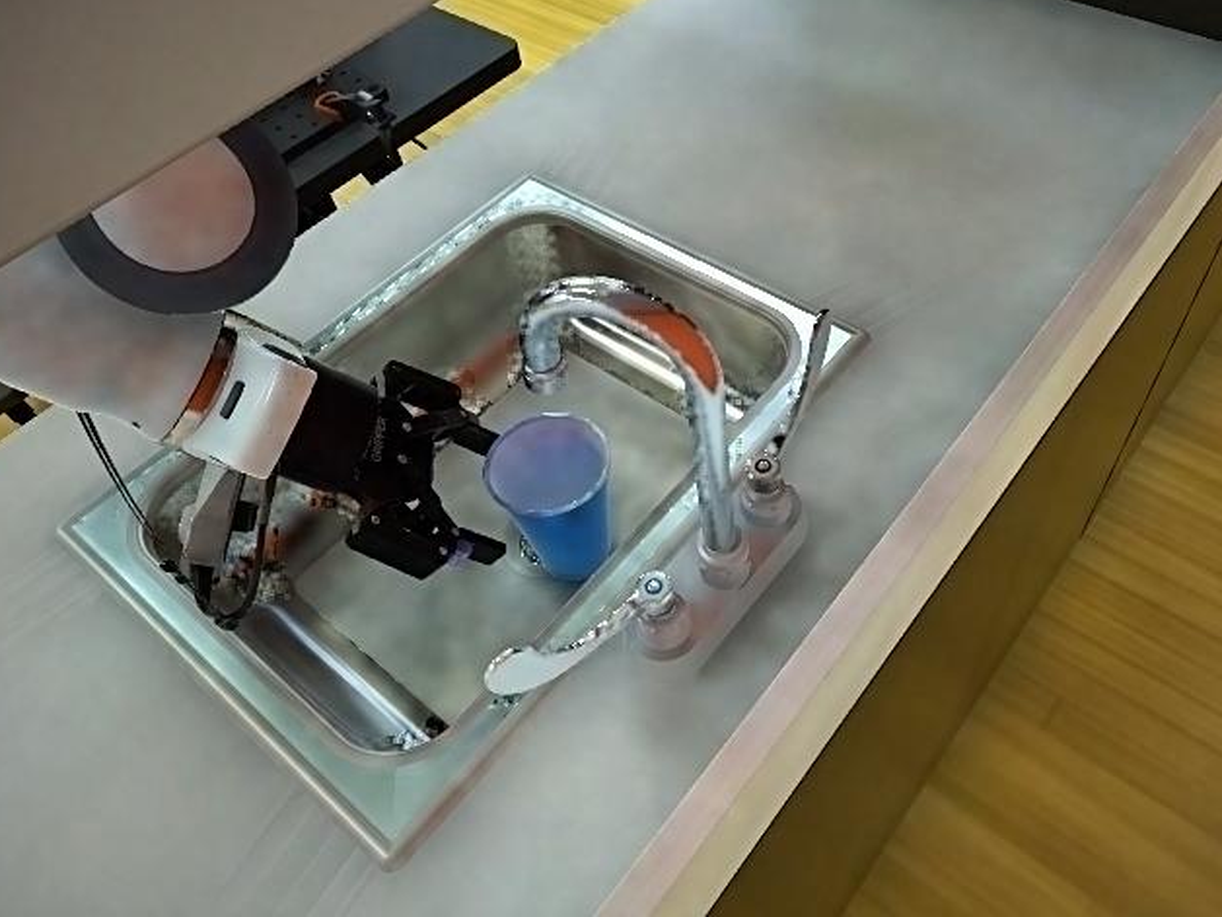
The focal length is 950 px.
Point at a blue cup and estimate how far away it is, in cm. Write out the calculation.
Location: (561, 522)
Edges: (492, 496), (609, 496)
Size in the image = 609 - 492 = 117 px
True size ≈ 8.2 cm
Depth = focal length × true size / size in the image = 950 × 8.2 / 117 = 66.6 cm
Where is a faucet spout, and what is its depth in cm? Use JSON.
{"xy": [547, 374], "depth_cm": 46.5}
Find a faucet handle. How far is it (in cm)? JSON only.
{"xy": [755, 474], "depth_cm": 56.3}
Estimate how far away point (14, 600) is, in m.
0.62
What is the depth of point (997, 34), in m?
0.95
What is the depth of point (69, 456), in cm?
69.7
